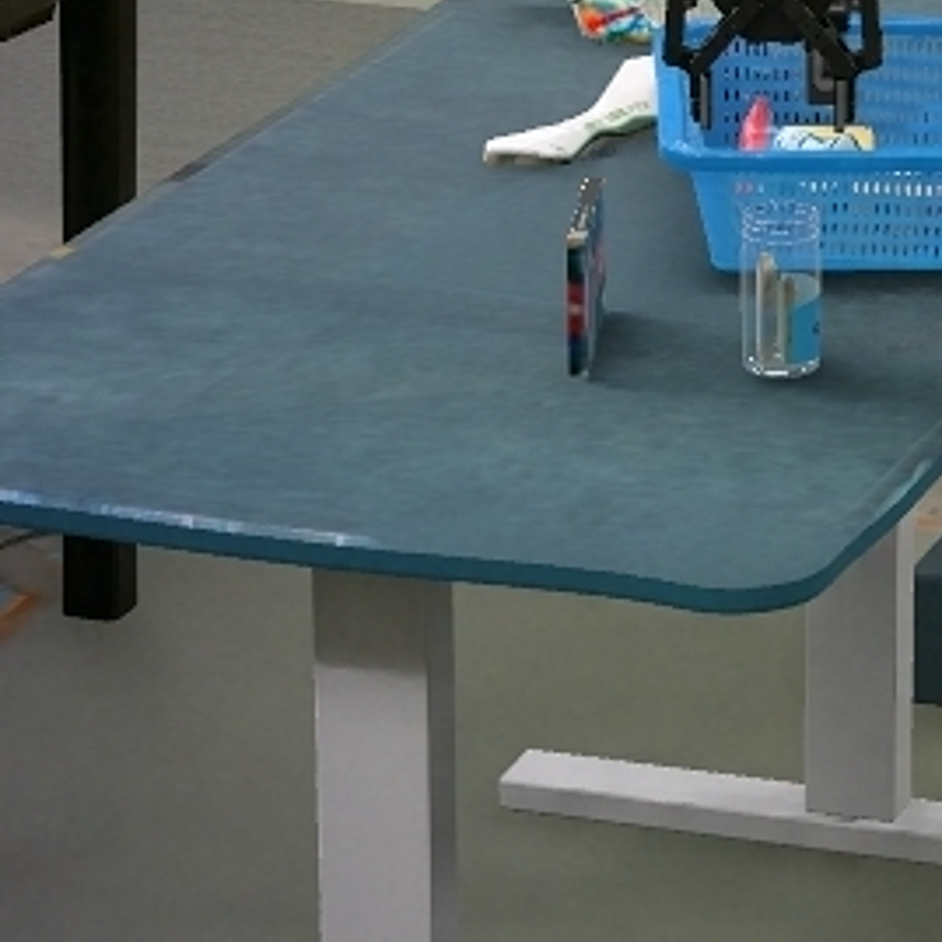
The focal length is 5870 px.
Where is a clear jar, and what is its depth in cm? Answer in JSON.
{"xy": [789, 295], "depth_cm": 390.2}
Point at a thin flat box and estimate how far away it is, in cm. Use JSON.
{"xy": [579, 362], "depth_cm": 391.7}
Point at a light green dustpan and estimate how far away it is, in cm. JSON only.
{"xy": [628, 12], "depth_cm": 467.5}
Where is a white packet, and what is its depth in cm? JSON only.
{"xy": [607, 124], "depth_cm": 442.8}
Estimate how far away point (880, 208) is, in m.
4.11
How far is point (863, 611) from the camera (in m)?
4.91
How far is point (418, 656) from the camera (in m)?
3.85
